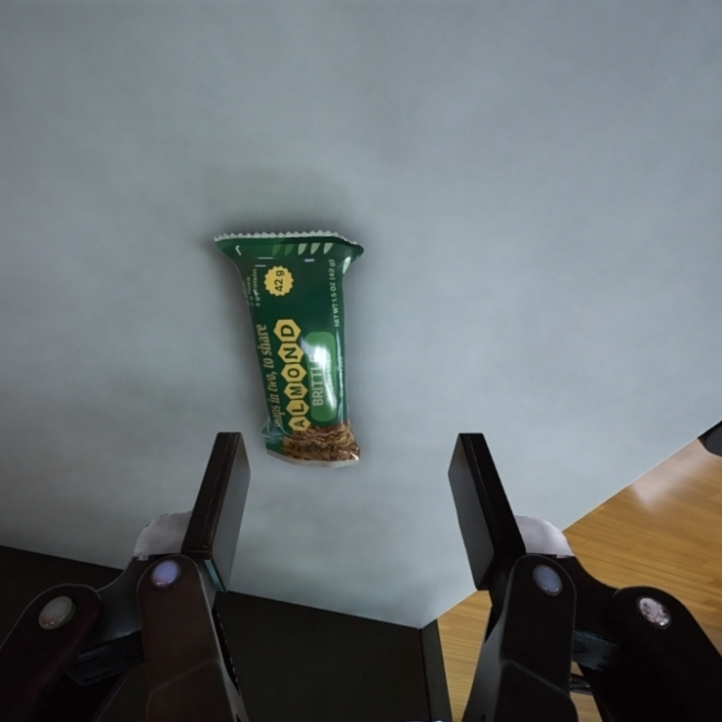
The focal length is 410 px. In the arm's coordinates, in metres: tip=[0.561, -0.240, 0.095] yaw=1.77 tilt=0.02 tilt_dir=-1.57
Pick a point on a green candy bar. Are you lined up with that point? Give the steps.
Green candy bar: at (305, 345)
Where the gripper would land: (349, 314)
Offset right in the picture: about -0.017 m
Offset up in the picture: about -0.001 m
Picture right, in the arm's axes = (cos(yaw), sin(yaw)) = (cos(1.77), sin(1.77)) = (-0.198, 0.980)
Picture up, in the arm's axes = (-sin(yaw), cos(yaw)) = (-0.980, -0.198)
Move = offset right * picture right + offset up * picture up = -0.017 * (-0.198, 0.980) + (-0.001) * (-0.980, -0.198) = (0.004, -0.016) m
New position = tip + move = (0.561, -0.240) + (0.004, -0.016) = (0.565, -0.256) m
Distance to move = sqrt(0.004^2 + (-0.016)^2) = 0.016 m
Lined up (within 0.02 m)? 0.016 < 0.02, so yes
